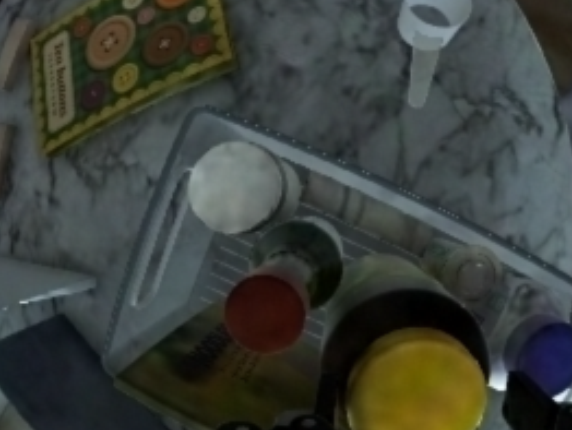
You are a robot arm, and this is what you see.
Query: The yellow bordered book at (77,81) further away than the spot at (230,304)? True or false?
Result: True.
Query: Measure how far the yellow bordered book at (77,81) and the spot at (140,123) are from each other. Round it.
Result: About 8 centimeters.
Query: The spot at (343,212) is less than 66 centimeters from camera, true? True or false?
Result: True.
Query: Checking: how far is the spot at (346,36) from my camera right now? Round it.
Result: About 29 centimeters.
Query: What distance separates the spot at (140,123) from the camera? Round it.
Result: About 31 centimeters.
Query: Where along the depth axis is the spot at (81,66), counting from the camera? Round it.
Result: About 31 centimeters.
